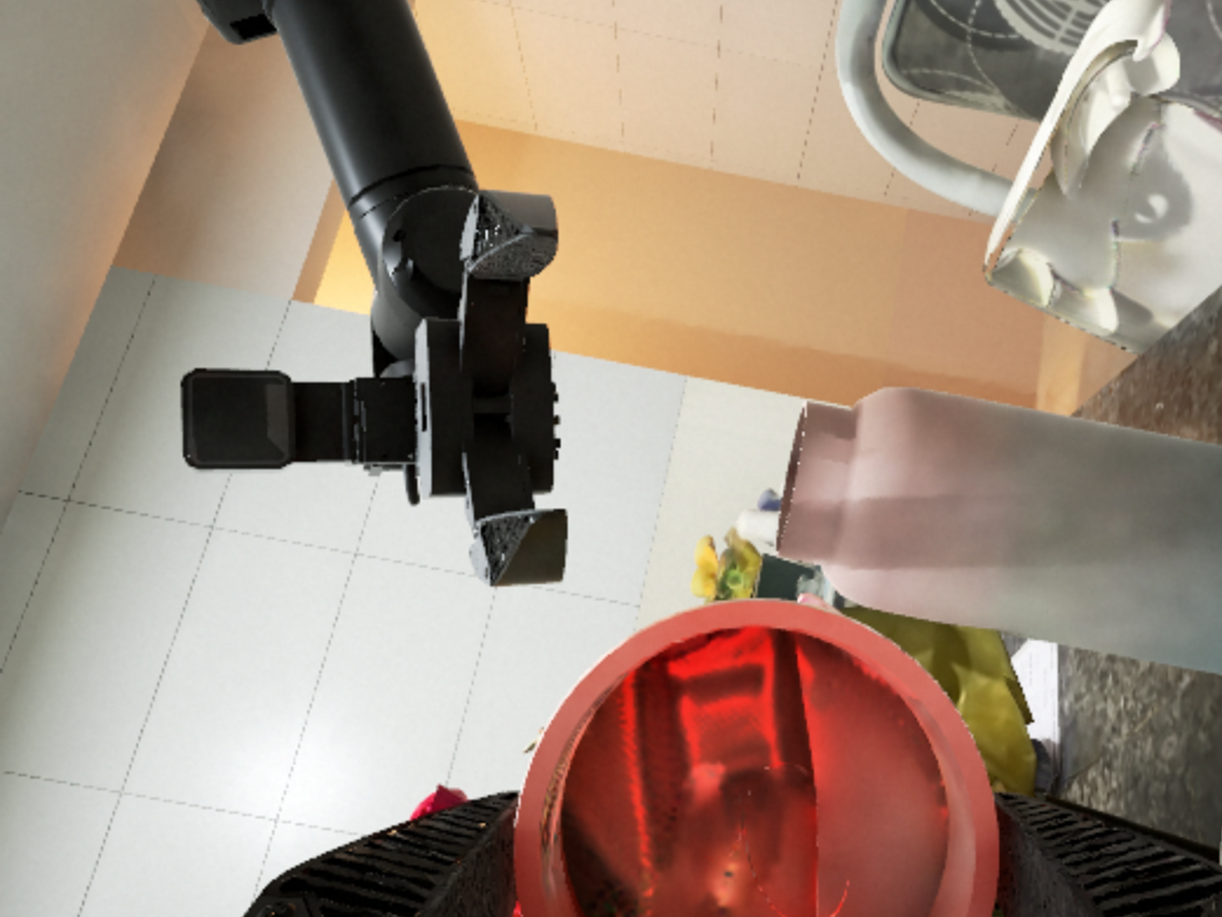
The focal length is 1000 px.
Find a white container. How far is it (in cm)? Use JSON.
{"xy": [1110, 231], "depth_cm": 64.9}
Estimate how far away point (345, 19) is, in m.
0.54
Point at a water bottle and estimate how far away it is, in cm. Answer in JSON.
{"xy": [1082, 568], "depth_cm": 40.6}
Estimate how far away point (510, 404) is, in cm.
44.3
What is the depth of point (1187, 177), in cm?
58.4
